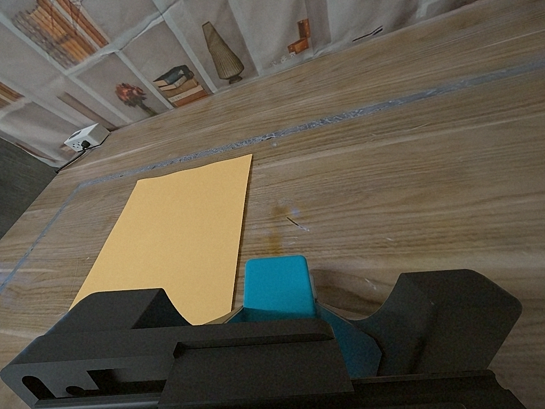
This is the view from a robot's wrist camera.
**how far away is the white power strip box @ (x=93, y=138) from the camera in this shot
(1) 0.673 meters (2) 0.341 meters**
(1) 0.673 meters

**What's the distance to point (x=3, y=116) from the camera position?
(1) 0.317 meters (2) 0.668 meters**
(2) 0.668 meters

**Is point (x=286, y=243) less than 0.6 meters away from where the picture was taken?
(1) No (2) Yes**
(2) Yes

